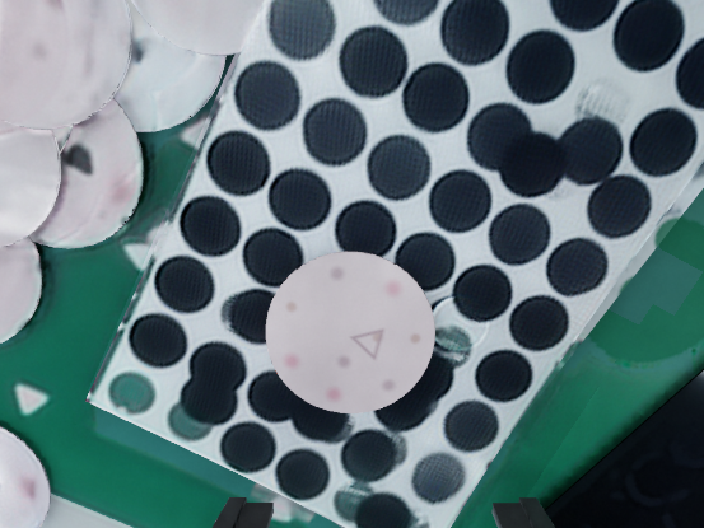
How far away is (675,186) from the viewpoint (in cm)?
9.7

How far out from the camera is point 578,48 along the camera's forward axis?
0.297 ft

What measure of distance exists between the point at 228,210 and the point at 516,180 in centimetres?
8.1

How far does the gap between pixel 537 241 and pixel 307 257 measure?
2.63 inches

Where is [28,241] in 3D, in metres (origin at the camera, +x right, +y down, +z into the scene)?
(-0.095, -0.007, 0.115)

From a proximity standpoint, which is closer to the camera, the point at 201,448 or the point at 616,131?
the point at 616,131

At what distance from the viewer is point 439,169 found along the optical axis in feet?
0.330

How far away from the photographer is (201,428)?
4.85 inches

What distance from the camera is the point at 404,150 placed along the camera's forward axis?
100 mm

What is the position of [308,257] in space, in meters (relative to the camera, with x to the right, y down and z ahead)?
(-0.012, -0.002, 0.109)

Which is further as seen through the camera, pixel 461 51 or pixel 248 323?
pixel 248 323

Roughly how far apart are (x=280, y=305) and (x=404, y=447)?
6.1 cm

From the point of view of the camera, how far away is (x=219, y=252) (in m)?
0.111

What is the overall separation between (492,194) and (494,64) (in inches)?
1.32

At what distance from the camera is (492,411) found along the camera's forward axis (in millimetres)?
117

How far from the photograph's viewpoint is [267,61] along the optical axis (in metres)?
0.097

